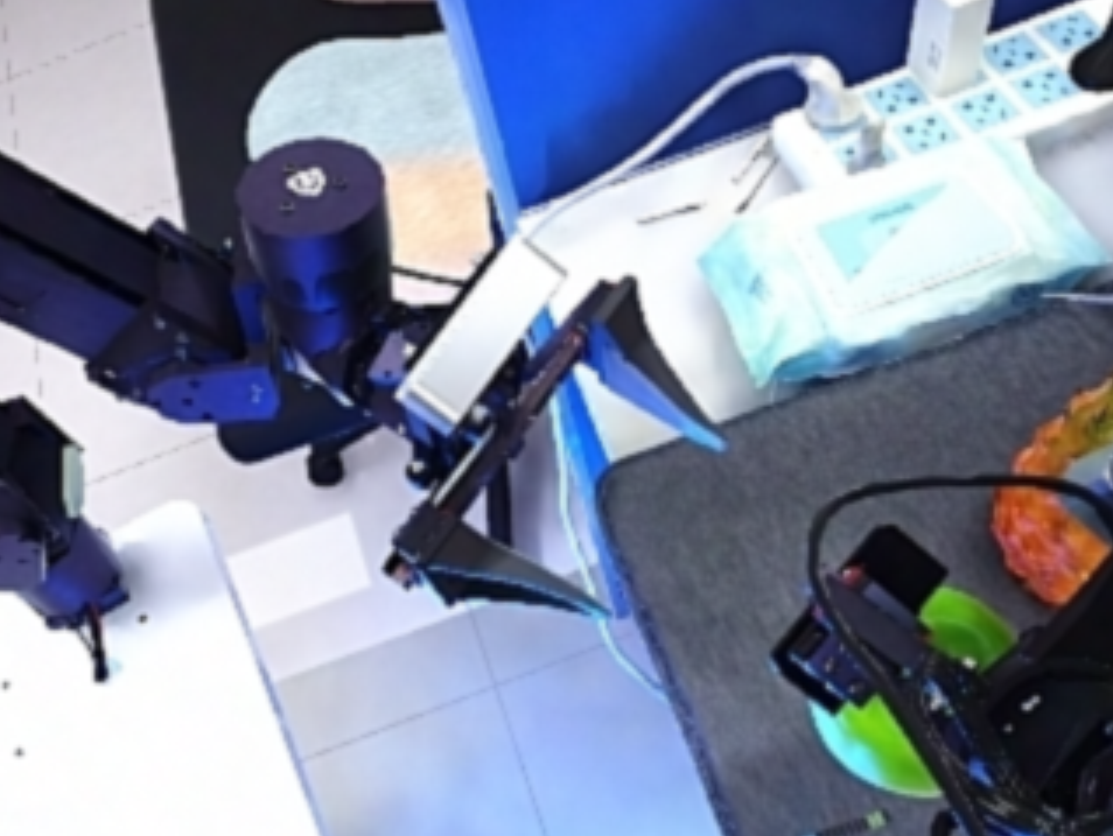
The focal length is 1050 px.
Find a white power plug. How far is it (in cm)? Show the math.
Position in the image: (845, 110)
Opposite edges: (791, 56), (847, 129)
Size in the image = sqrt((847 - 791)^2 + (129 - 56)^2) = 92 px
Real size ≈ 6.2 cm
Depth = focal length * real size / size in the image = 1050 * 6.2 / 92 = 70.8 cm
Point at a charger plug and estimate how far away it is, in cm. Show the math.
Position in the image: (946, 8)
Opposite edges: (913, 18), (986, 34)
Size in the image = sqrt((986 - 913)^2 + (34 - 18)^2) = 75 px
Real size ≈ 4.7 cm
Depth = focal length * real size / size in the image = 1050 * 4.7 / 75 = 65.8 cm
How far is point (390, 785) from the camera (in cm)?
137.3
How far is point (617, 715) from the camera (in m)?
1.353
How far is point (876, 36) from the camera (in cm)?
73.5
